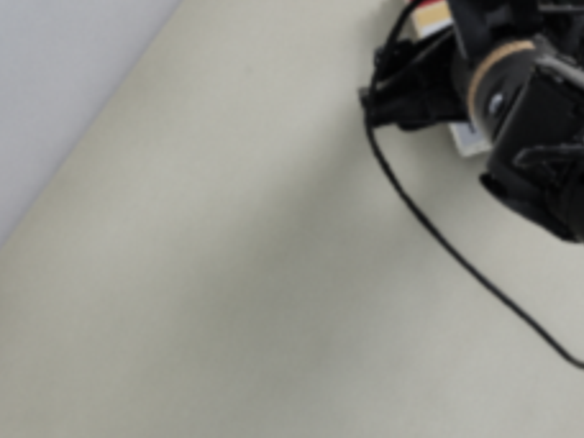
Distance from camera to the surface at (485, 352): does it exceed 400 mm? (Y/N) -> Y
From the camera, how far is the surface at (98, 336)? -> The depth is 732 mm.
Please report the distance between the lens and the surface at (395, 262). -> It's 713 mm away.
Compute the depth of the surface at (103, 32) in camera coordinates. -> 706 mm.
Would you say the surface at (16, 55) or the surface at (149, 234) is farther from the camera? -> My answer is the surface at (149, 234).
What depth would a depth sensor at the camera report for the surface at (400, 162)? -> Somewhere near 726 mm.
